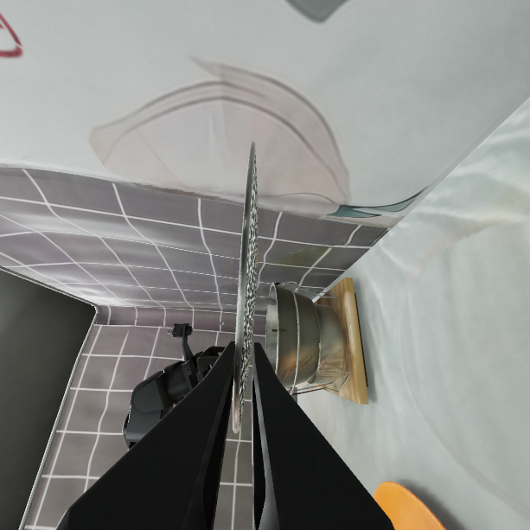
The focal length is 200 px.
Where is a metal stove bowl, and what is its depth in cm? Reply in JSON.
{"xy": [303, 358], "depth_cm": 35.0}
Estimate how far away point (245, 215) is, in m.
0.099
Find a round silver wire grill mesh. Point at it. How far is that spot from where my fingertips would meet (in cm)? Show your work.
Where the fingertips would meet: at (244, 352), depth ≈ 10.7 cm
Round silver wire grill mesh: at (250, 192), depth ≈ 10.4 cm
Forward = object depth - fingertip depth = 10.4 - 10.7 = -0.3 cm
Right of the fingertips ≈ 0.3 cm
Down from the fingertips ≈ -8.2 cm
Distance = √(forward² + right² + down²) = √((-0.3)² + 0.3² + (-8.2)²) = 8.2 cm
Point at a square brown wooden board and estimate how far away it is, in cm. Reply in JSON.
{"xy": [357, 385], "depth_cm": 32.1}
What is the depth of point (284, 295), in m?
0.391
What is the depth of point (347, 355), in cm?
35.8
